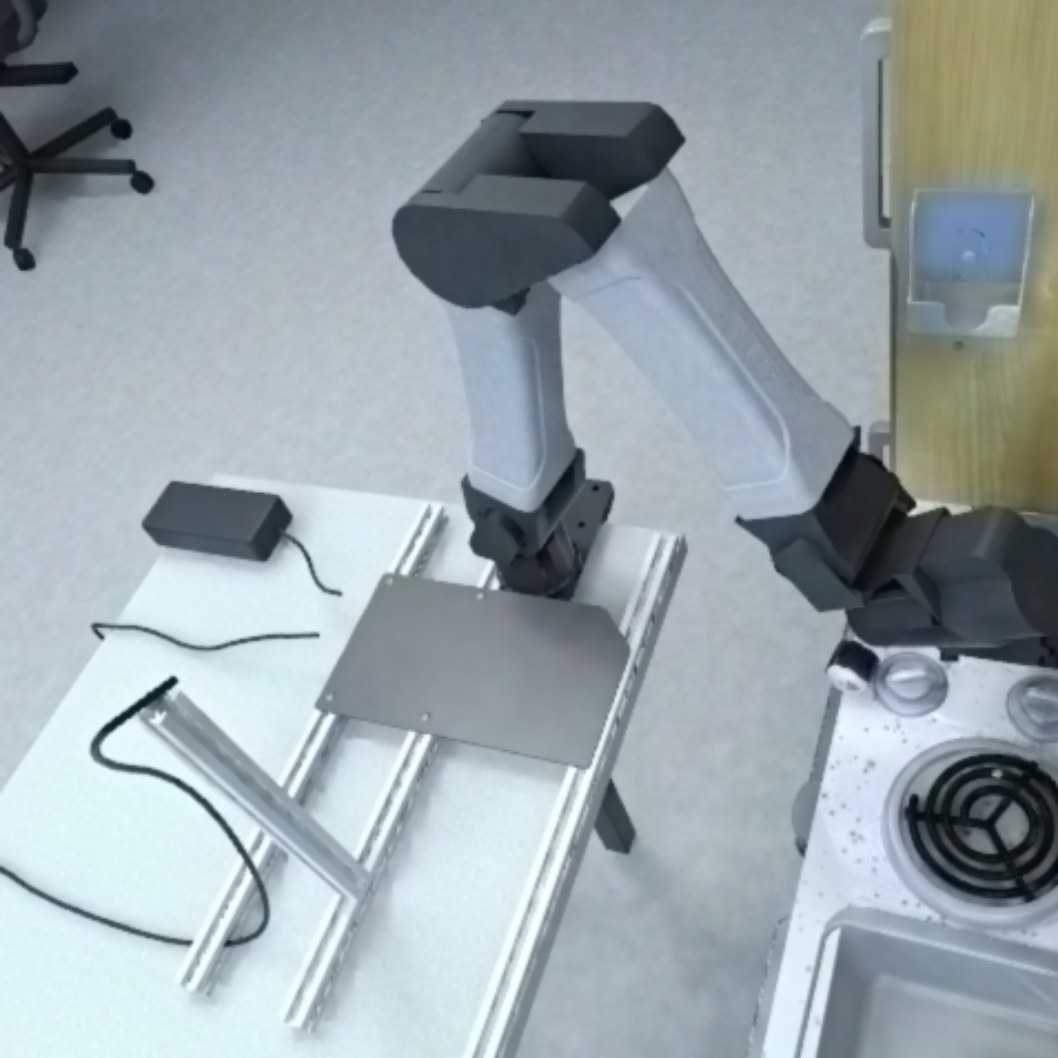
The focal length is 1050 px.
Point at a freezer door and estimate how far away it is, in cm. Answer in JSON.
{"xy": [875, 222], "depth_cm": 75.0}
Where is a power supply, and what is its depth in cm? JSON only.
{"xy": [238, 524], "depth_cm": 93.7}
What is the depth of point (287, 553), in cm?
95.0
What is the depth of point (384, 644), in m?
0.832
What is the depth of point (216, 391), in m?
2.214
